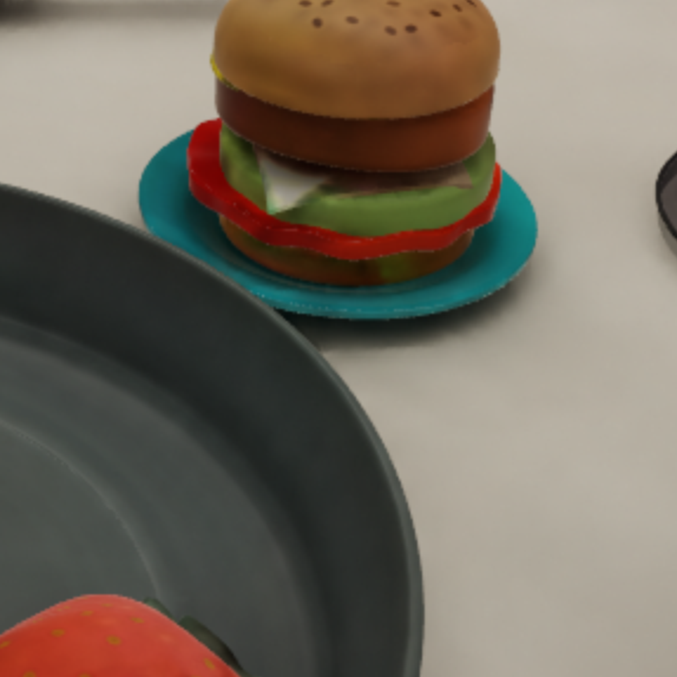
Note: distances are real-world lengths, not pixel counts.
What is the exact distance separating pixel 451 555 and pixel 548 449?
4.2 cm

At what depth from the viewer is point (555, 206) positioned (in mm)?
408

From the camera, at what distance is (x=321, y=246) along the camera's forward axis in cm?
34.4

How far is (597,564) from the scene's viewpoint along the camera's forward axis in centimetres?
29.0

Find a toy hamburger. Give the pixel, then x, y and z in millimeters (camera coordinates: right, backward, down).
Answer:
(371, 53), at (7, -330, -61)

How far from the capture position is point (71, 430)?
299mm

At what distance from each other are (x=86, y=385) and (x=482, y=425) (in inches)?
3.35

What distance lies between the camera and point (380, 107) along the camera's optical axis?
1.090 ft

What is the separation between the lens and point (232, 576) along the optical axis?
0.267 metres

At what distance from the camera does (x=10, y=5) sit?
496mm

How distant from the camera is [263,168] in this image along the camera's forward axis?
349mm

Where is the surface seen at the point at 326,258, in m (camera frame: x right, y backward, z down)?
(-0.003, -0.353, -0.018)

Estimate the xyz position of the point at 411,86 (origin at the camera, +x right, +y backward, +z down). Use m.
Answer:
(0.016, -0.332, -0.054)

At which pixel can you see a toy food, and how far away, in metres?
(468, 123), 0.348 metres

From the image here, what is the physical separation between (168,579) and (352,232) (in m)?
0.110
